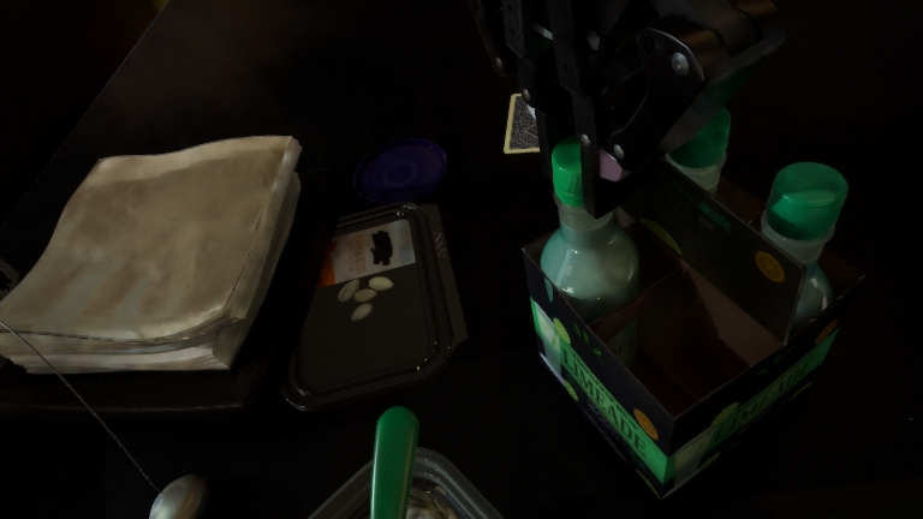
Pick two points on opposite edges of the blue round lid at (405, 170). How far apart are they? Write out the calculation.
Physical span ≈ 8.7 cm
Endpoints: (354, 176), (446, 167)
Span in pixels = √((446 − 354)² + (176 − 167)²) = 92 px
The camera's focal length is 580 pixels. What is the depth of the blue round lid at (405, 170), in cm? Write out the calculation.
Distance from the camera = focal length × physical span ÷ span in pixels = 580 × 8.7 ÷ 92 = 54.8 cm
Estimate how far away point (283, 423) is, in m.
0.39
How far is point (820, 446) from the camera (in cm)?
31.7
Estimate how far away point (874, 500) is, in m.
0.29
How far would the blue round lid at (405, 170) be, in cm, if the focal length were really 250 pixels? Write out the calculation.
Distance from the camera = focal length × physical span ÷ span in pixels = 250 × 8.7 ÷ 92 = 23.6 cm
